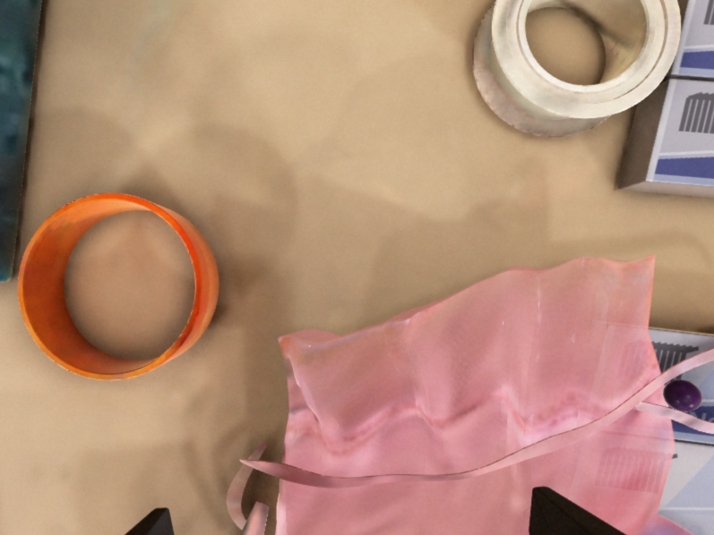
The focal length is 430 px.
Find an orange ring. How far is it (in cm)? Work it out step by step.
Location: (50, 316)
Edge pixels: (27, 328), (205, 239)
Size in pixels = √((205 − 27)² + (328 − 239)²) = 199 px
Real size ≈ 5.8 cm
Depth = focal length × real size / size in pixels = 430 × 5.8 / 199 = 12.5 cm
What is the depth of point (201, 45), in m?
0.150
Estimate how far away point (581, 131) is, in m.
0.143
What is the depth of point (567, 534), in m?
0.081
